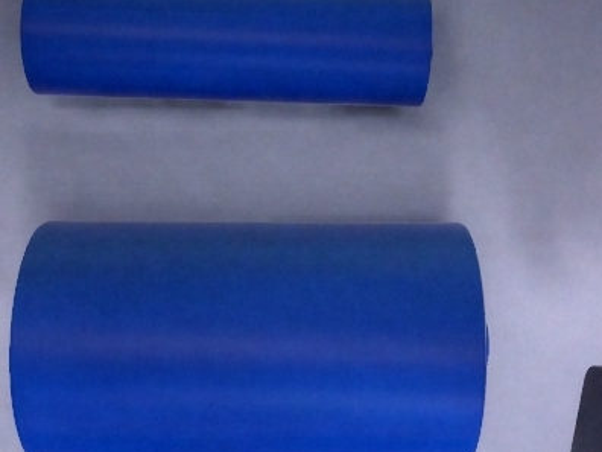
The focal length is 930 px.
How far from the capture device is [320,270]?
115 millimetres

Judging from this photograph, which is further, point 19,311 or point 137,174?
point 137,174

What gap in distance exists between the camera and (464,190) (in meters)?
0.135

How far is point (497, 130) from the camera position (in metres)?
0.131

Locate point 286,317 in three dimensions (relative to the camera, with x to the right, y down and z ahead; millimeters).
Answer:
(-2, 11, 112)

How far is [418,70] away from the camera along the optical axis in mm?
111

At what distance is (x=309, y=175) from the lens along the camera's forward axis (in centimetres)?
13.4

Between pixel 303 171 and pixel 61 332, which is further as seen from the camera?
pixel 303 171

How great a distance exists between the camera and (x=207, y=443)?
0.115m

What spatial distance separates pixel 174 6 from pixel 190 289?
0.034m

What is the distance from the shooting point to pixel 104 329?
0.111m

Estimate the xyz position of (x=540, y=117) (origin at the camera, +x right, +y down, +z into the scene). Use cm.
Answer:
(3.3, -1.5, 13.0)

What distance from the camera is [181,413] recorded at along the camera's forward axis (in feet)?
0.368

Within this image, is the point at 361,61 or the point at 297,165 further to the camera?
the point at 297,165
